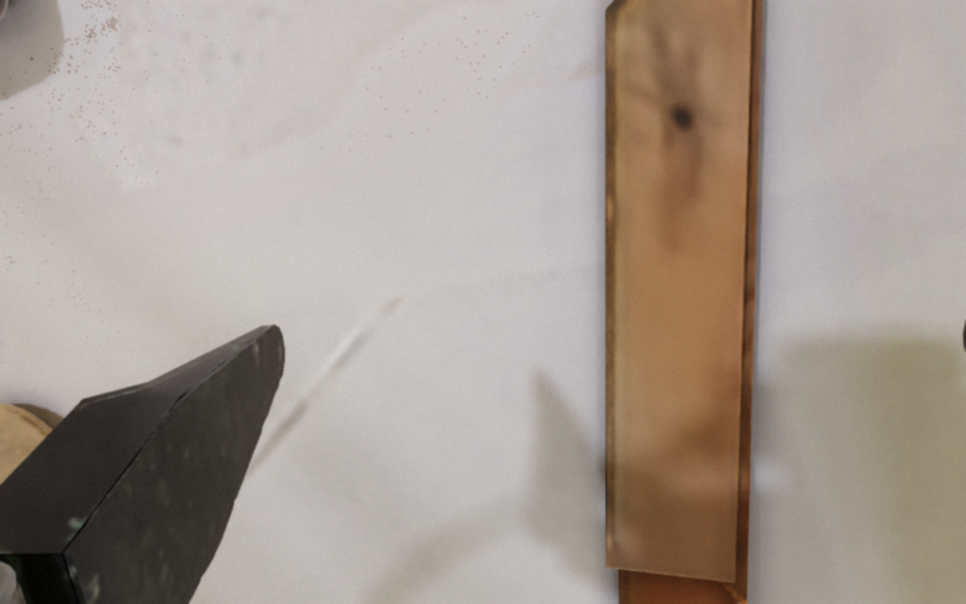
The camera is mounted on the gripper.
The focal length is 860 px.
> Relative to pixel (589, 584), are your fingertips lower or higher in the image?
The fingertips are higher in the image.
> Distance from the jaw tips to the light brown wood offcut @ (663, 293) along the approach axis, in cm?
About 7.5 centimeters.
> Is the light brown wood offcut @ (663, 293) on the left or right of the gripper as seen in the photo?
From what I can see, right.
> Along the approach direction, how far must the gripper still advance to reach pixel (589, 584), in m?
Approximately 0.084 meters.
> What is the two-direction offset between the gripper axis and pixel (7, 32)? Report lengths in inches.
Move 7.1 inches left and 0.9 inches up.
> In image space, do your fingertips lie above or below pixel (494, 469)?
The fingertips appear above pixel (494, 469) in the image.
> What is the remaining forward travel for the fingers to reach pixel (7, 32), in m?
Pixel (7, 32): 0.151 meters.
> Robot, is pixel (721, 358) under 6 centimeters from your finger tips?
No
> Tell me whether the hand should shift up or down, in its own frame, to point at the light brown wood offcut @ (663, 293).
It's down.
